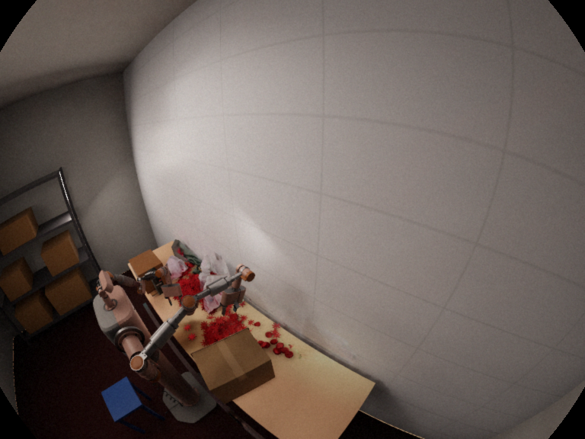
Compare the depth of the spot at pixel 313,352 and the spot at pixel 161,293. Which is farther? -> spot at pixel 161,293
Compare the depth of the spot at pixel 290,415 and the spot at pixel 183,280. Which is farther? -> spot at pixel 183,280
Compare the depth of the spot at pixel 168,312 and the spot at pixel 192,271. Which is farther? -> spot at pixel 192,271
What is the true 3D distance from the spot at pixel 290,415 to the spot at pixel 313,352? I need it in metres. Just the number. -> 0.4
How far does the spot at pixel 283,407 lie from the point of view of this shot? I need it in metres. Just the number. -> 1.0
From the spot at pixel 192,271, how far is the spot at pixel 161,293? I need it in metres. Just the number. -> 0.4
